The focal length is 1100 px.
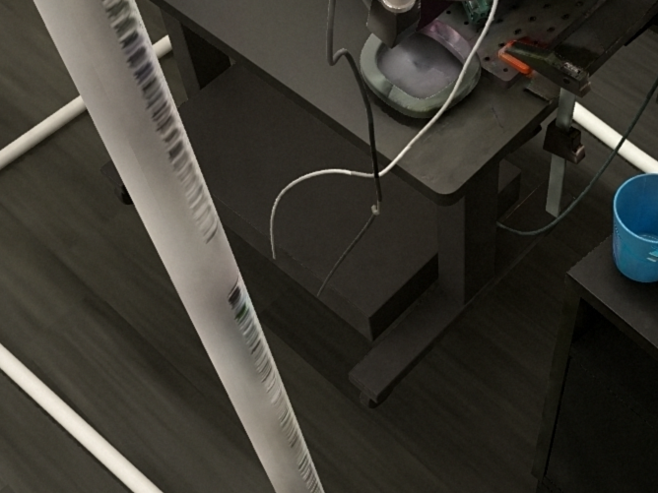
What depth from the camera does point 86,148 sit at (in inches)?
96.15

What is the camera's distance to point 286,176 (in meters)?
1.98

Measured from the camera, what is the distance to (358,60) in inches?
46.83

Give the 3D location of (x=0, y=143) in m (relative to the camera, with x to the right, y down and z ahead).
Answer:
(-0.729, -0.230, 2.472)

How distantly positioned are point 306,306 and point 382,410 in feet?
0.90

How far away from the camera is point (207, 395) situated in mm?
2076

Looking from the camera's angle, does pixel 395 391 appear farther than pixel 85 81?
Yes

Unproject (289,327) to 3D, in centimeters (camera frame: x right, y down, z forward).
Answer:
(-7.7, 15.7, 214.2)

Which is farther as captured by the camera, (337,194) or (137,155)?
(337,194)

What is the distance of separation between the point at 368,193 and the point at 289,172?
0.504ft

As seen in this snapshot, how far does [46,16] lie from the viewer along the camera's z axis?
0.39 m

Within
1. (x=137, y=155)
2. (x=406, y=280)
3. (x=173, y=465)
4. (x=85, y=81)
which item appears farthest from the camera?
(x=173, y=465)

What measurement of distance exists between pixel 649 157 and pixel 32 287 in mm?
1294

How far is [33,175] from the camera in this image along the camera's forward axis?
241.1cm

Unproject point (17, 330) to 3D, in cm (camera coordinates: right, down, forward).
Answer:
(-61.4, 16.5, 219.5)

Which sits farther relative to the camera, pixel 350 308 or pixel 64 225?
pixel 64 225

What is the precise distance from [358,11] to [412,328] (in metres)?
0.78

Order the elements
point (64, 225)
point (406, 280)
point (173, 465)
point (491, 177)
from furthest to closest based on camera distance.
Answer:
point (64, 225), point (173, 465), point (406, 280), point (491, 177)

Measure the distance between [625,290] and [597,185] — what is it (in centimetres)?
129.7

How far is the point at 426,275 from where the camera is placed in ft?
6.17

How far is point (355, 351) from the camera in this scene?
82.60 inches

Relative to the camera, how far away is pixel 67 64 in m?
0.41
